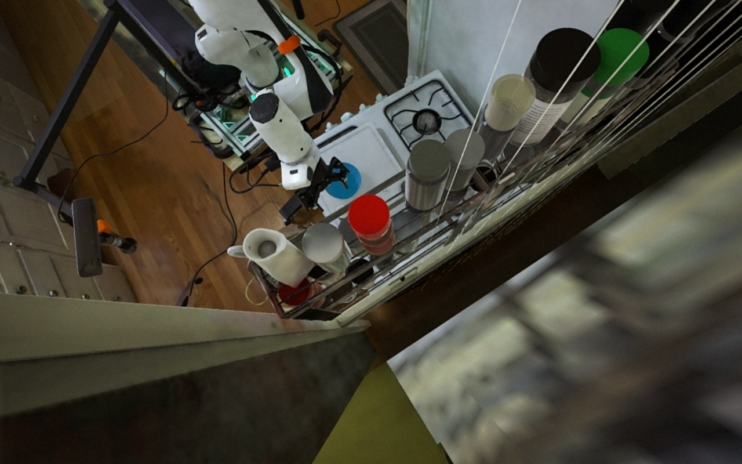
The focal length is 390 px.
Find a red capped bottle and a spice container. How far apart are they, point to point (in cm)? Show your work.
Red capped bottle: pixel (374, 220), depth ≈ 39.7 cm
Spice container: pixel (504, 105), depth ≈ 40.4 cm
Offset in the image plane ≈ 18.0 cm
Depth offset = 40.4 − 39.7 = 0.7 cm
Distance = √(offset in the image plane² + depth offset²) = √(18.0² + 0.7²) = 18.0 cm
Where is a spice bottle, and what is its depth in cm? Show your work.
Position in the image: (436, 166)
Edges: (406, 167), (446, 181)
Apparent span = √((446 − 406)² + (181 − 167)²) = 42 px
Physical span ≈ 4.6 cm
Depth = focal length × physical span / apparent span = 390 × 4.6 / 42 = 42.7 cm
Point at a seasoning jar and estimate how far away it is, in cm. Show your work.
Position in the image: (324, 252)
Edges: (313, 262), (342, 233)
Apparent span = √((342 − 313)² + (262 − 233)²) = 41 px
Physical span ≈ 4.3 cm
Depth = focal length × physical span / apparent span = 390 × 4.3 / 41 = 40.9 cm
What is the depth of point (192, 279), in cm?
222.3
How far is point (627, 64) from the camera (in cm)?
40.0
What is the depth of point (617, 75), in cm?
40.5
